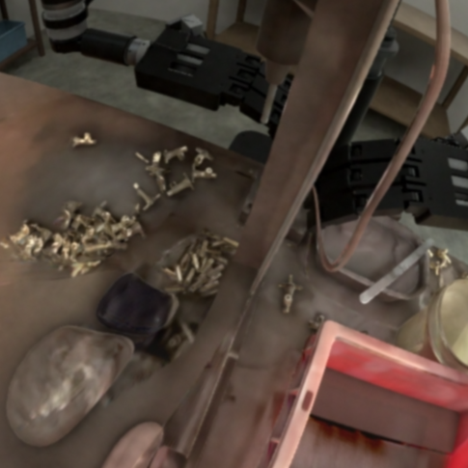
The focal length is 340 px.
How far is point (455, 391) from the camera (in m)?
0.31
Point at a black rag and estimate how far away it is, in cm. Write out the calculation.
Location: (153, 308)
Endpoints: (106, 292), (164, 324)
Apparent size = sqrt((164 - 106)^2 + (324 - 292)^2) = 66 px
Physical size ≈ 8.6 cm
Distance from the camera = focal length * physical size / apparent size = 340 * 8.6 / 66 = 44.3 cm
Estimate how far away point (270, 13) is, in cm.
25.8
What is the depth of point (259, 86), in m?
0.45
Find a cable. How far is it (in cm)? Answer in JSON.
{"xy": [431, 93], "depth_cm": 19.6}
